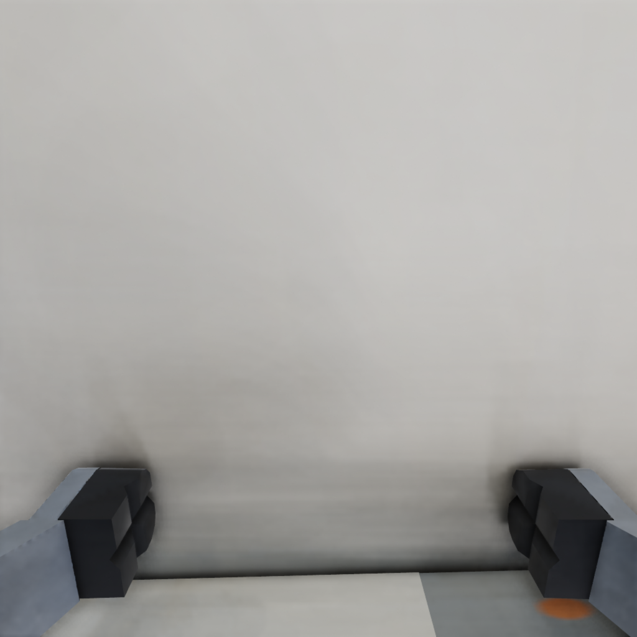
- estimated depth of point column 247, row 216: 8.1cm
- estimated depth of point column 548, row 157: 7.7cm
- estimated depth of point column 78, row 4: 7.2cm
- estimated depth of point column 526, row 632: 8.5cm
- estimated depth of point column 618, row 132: 7.6cm
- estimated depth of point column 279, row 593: 9.7cm
